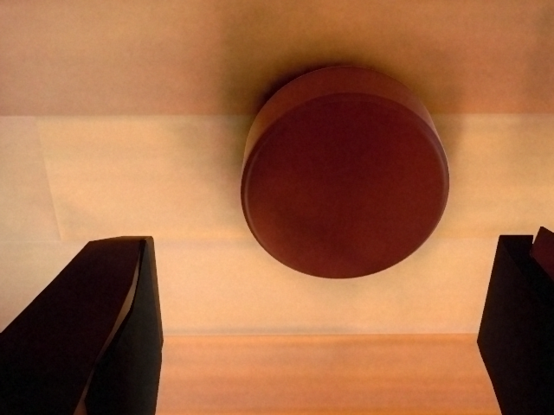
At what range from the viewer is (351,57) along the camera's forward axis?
0.396 feet

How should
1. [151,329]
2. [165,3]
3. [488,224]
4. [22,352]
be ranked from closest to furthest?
[22,352]
[151,329]
[165,3]
[488,224]

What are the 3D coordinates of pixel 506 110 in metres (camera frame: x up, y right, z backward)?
(0.020, 0.048, -0.127)

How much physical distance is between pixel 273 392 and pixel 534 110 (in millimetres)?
97

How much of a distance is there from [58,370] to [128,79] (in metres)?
0.07

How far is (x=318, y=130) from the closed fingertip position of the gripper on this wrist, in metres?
0.03

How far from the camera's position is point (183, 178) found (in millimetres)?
134

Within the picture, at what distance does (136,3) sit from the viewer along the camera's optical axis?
115 millimetres

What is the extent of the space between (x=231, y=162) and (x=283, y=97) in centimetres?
2.2

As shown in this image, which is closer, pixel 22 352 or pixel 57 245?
pixel 22 352

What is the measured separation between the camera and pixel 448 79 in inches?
4.85

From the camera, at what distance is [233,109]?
12.6 cm

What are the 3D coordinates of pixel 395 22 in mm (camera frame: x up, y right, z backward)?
(36, 23, -118)

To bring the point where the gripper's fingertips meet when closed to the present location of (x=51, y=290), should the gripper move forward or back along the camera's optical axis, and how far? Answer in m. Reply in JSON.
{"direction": "back", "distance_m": 0.021}

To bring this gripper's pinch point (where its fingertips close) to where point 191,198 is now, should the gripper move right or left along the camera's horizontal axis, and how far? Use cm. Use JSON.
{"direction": "left", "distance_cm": 2.7}

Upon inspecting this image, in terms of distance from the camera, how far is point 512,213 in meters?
0.14

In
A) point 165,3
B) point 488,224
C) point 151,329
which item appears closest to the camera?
point 151,329

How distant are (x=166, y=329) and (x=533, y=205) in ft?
0.31

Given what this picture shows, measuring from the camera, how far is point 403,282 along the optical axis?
0.487 feet

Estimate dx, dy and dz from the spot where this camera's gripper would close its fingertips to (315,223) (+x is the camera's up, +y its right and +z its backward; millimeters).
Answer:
(9, 0, -19)

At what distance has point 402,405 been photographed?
6.67 inches

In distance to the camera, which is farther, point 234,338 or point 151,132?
point 234,338

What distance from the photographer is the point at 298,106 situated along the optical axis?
0.360 ft

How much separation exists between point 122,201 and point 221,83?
36 millimetres

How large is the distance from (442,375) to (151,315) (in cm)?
9.9

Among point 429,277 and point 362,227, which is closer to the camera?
point 362,227

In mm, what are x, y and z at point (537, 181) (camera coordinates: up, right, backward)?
(6, 58, -135)
